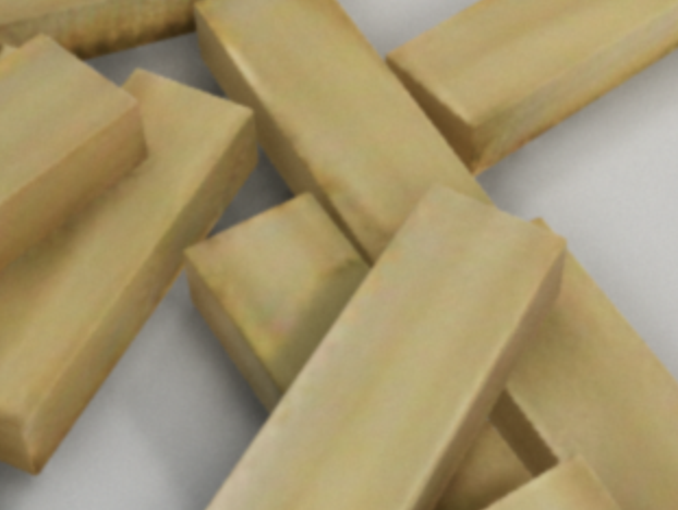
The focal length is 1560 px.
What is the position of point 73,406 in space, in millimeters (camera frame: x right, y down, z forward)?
(-29, 17, 172)

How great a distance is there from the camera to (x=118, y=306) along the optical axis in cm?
17.4

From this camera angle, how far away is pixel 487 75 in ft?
0.627

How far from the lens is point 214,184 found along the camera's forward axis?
18.6cm

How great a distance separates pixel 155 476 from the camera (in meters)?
0.170

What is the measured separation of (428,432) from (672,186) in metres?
0.060

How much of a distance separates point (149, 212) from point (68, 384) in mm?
23

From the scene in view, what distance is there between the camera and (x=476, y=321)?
0.515ft

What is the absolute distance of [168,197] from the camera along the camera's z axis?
0.595 feet

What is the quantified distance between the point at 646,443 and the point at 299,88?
0.063 metres

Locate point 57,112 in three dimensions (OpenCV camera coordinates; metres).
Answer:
(-0.031, -0.016, 0.176)

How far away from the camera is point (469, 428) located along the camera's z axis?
15.6 cm

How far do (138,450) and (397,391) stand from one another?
0.035m

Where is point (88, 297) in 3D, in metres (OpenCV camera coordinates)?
(-0.027, 0.005, 0.173)

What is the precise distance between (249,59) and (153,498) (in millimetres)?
57

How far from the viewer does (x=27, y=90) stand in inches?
7.03

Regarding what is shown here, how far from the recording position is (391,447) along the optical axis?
5.84 inches
